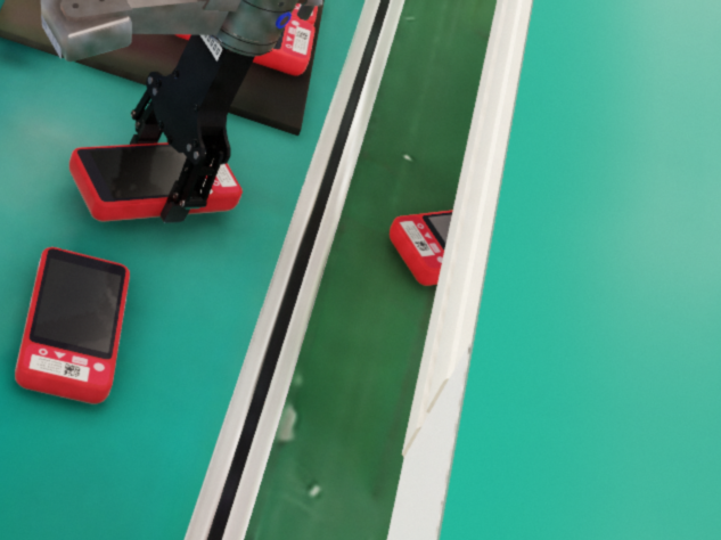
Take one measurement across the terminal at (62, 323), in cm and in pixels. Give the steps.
Real size ≈ 6.2 cm
Opposite edges: (27, 315), (119, 336)
Size in pixels = sqrt((119 - 27)^2 + (336 - 315)^2) = 94 px
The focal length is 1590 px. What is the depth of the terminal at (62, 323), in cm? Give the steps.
Distance from the camera = focal length * real size / size in pixels = 1590 * 6.2 / 94 = 104.9 cm
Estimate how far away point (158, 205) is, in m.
1.16
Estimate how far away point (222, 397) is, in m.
1.09
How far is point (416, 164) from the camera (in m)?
1.35
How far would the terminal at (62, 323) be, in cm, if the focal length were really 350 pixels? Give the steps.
Distance from the camera = focal length * real size / size in pixels = 350 * 6.2 / 94 = 23.1 cm
